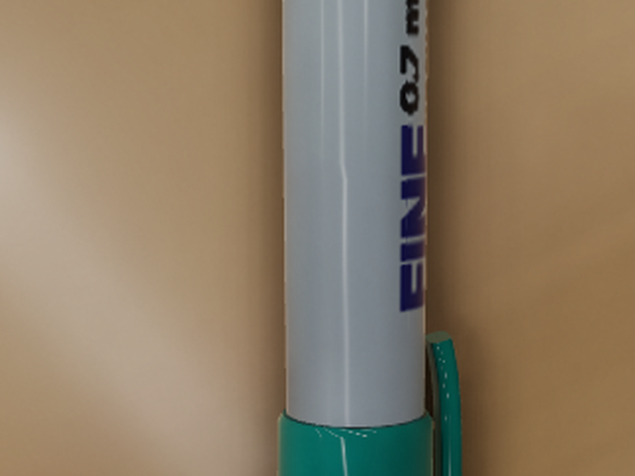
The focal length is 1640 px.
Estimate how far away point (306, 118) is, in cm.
11.6
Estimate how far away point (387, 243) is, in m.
0.118
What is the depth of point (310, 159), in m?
0.117
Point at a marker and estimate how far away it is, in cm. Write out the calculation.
Position in the image: (373, 339)
Endpoints: (284, 171), (426, 171)
Size in the image = 426 - 284 = 142 px
Physical size ≈ 1.0 cm
Depth = focal length * physical size / size in the image = 1640 * 1.0 / 142 = 11.5 cm
